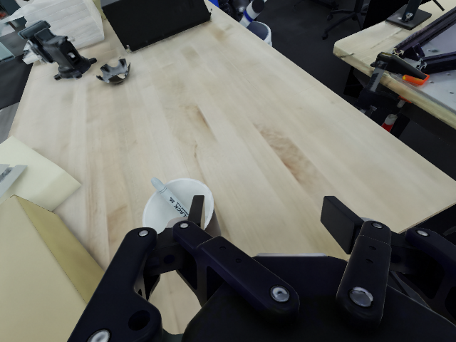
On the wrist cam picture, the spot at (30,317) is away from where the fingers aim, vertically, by 0.154 m down.
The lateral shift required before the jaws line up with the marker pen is 0.111 m left.
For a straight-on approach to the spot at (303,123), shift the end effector 0.135 m right and 0.028 m up.
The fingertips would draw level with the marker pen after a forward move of 0.095 m.
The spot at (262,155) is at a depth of 0.408 m.
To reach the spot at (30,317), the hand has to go left.
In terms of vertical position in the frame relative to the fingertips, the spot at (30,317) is further down.
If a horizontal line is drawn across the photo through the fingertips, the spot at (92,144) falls above it.
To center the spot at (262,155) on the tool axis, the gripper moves 0.047 m right and 0.028 m down.
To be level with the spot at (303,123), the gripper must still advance 0.289 m.
